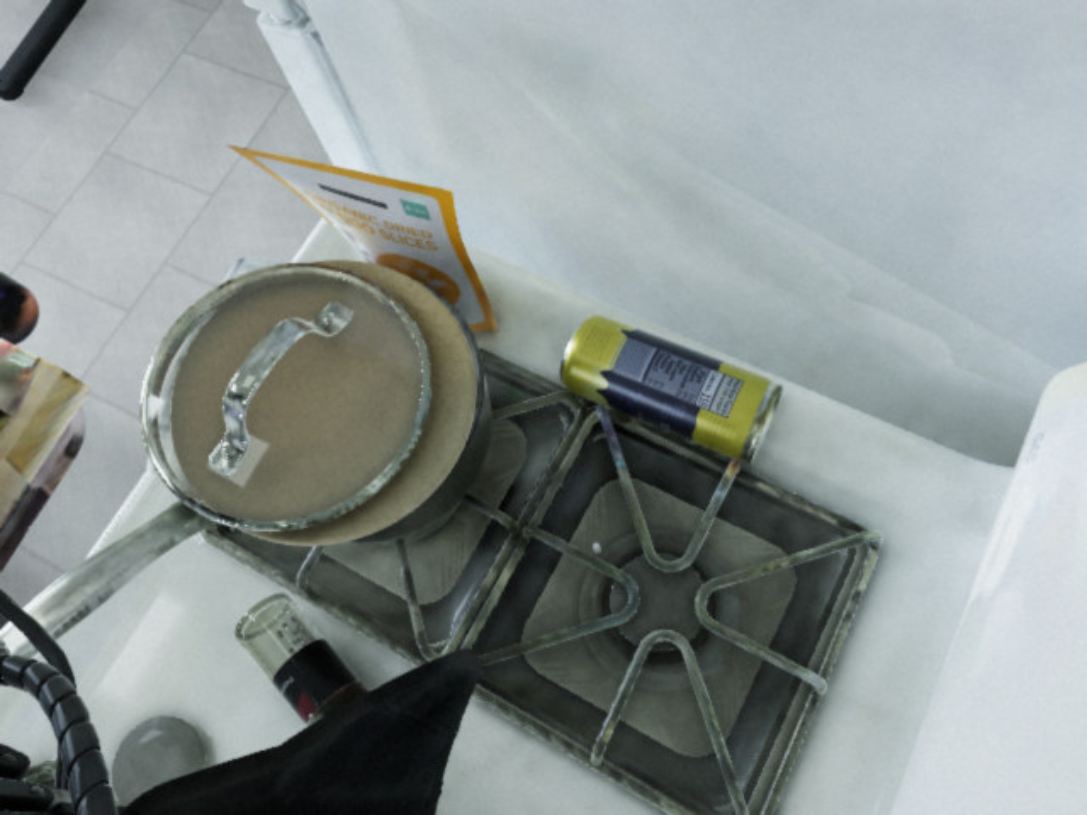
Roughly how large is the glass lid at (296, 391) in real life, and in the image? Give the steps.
Actual size ≈ 16.7 cm
Edges: (153, 463), (419, 330)
Size in pixels = √((419 - 153)² + (463 - 330)²) = 297 px
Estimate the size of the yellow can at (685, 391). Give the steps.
Actual size ≈ 14.4 cm
Edges: (566, 344), (769, 425)
Size in pixels = √((769 - 566)² + (425 - 344)²) = 219 px
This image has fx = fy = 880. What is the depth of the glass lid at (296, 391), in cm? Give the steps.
Distance from the camera = focal length · actual size / size in pixels = 880 · 16.7 / 297 = 49.5 cm
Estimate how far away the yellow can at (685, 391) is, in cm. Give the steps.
Distance from the camera = focal length · actual size / size in pixels = 880 · 14.4 / 219 = 57.9 cm
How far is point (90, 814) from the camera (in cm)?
24.8
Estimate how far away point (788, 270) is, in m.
0.62
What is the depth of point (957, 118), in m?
0.43
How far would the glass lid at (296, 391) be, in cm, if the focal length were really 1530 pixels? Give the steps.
Distance from the camera = focal length · actual size / size in pixels = 1530 · 16.7 / 297 = 86.0 cm
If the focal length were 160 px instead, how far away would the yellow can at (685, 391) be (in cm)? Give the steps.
Distance from the camera = focal length · actual size / size in pixels = 160 · 14.4 / 219 = 10.5 cm
